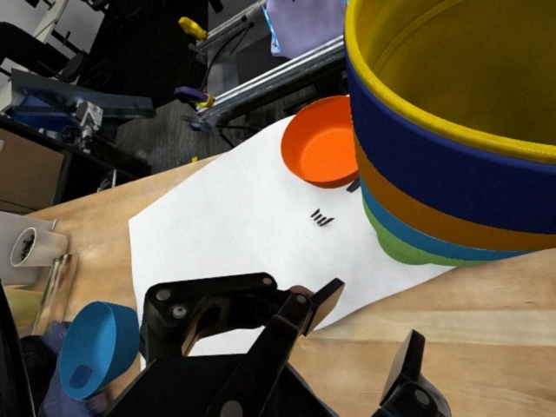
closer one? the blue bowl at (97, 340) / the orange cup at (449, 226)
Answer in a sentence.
Of the blue bowl at (97, 340) and the orange cup at (449, 226), the camera is closer to the orange cup.
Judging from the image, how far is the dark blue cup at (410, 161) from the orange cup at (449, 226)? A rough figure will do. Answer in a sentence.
The Euclidean distance from the dark blue cup at (410, 161) to the orange cup at (449, 226) measures 3 centimetres.
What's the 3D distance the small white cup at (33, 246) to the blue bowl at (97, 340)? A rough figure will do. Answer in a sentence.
A string stretched from the small white cup at (33, 246) to the blue bowl at (97, 340) would measure 25 centimetres.
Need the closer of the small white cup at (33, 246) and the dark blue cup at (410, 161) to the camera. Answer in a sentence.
Out of the small white cup at (33, 246) and the dark blue cup at (410, 161), closest to the camera is the dark blue cup.
